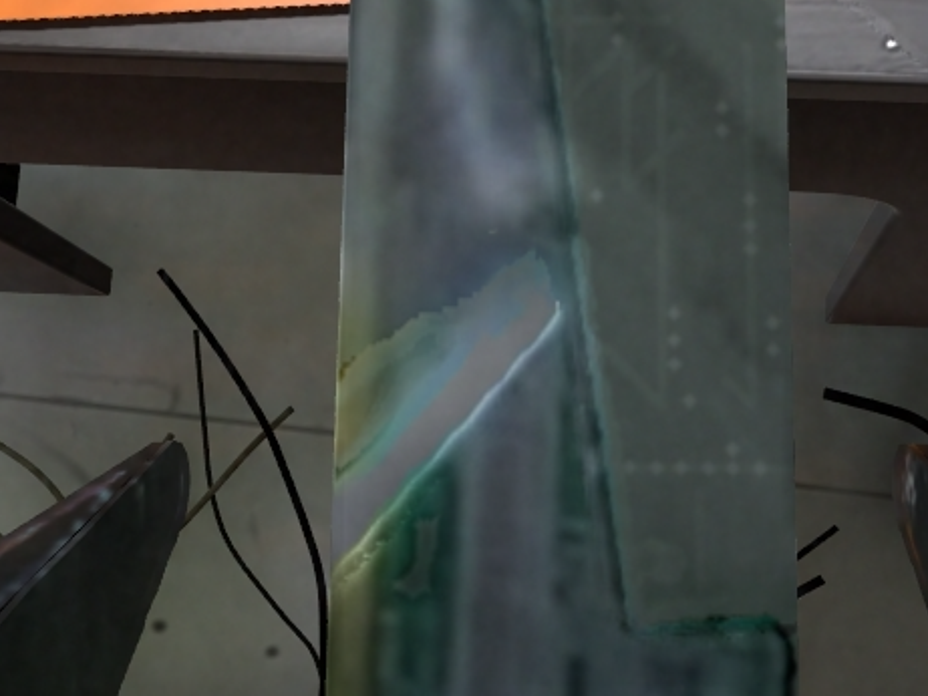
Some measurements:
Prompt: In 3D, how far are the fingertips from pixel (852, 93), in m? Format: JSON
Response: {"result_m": 0.138}

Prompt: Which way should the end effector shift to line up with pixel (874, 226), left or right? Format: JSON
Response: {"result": "right"}

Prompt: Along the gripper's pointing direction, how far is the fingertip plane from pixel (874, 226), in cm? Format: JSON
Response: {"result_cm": 26.1}

